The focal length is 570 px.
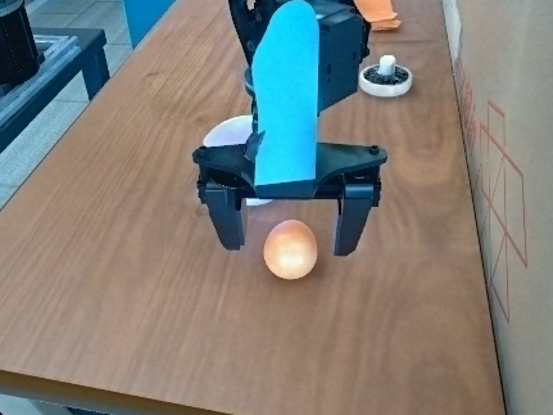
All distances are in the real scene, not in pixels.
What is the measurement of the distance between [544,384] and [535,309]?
0.033 m

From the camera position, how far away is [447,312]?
0.323 meters

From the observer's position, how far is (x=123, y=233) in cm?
38.0

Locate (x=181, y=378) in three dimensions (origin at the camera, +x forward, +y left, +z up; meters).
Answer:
(0.293, 0.049, -0.087)

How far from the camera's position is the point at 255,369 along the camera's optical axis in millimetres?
296

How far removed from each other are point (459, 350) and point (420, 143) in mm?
194

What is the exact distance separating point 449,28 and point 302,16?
1.466 feet

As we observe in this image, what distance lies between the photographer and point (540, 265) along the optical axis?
0.832 ft

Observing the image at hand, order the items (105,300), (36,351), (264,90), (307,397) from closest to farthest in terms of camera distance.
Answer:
1. (264,90)
2. (307,397)
3. (36,351)
4. (105,300)

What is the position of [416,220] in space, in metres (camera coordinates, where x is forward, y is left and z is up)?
(0.383, -0.091, -0.008)

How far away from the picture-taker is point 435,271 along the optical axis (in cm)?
34.7

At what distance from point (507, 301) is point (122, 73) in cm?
42.4

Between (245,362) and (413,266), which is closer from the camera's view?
(245,362)

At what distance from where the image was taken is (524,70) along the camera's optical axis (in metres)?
0.304

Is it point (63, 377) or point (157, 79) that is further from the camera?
point (157, 79)

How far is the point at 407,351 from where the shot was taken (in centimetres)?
30.4

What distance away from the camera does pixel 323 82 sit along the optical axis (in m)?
0.235

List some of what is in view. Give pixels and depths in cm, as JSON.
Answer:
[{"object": "orange egg", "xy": [285, 242], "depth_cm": 32.5}]
